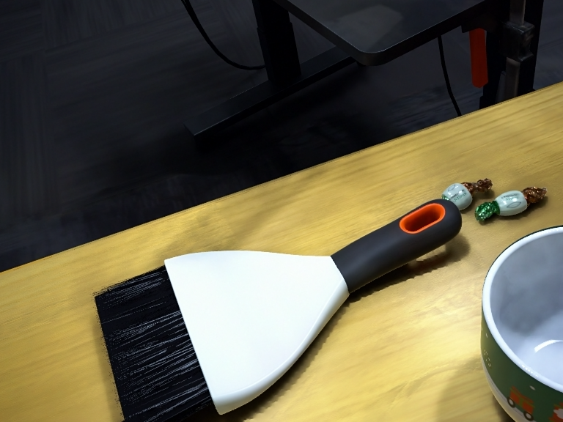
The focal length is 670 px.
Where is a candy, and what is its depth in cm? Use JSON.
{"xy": [519, 198], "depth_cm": 53.6}
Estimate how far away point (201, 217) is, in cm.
60.5
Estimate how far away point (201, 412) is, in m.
0.47
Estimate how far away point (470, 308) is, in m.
0.49
